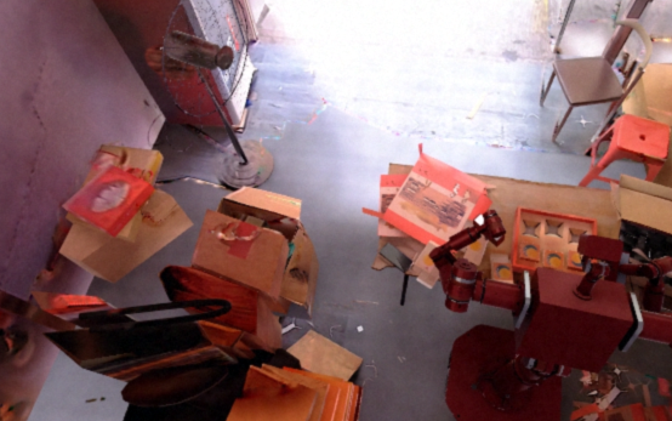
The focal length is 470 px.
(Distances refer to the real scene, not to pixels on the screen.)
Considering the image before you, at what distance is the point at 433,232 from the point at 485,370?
31.91 inches

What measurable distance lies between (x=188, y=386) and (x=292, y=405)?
0.600 meters

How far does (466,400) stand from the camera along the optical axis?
2.391m

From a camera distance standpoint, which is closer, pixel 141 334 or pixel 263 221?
pixel 141 334

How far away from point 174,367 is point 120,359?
28.4cm

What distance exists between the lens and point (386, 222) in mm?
2318

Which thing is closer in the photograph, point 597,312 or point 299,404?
point 597,312

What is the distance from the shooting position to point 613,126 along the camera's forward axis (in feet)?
9.631

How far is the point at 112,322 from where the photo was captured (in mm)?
2524

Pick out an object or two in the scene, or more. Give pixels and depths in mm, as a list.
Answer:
- red gift package (126,204): 2708 mm
- printed flat cardboard sheet (425,210): 2311 mm
- standing fan (201,52): 2344 mm

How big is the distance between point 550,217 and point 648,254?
43.5 centimetres

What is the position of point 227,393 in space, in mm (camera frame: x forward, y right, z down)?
(2433, -554, 937)

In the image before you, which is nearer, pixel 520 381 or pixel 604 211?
pixel 520 381

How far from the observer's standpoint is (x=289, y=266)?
8.585ft

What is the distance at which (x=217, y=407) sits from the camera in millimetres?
2428

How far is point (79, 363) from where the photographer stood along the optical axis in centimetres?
211.8

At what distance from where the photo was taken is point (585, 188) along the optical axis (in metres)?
2.331

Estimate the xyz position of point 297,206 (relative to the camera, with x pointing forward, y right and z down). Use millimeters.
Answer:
(2768, -224, -22)
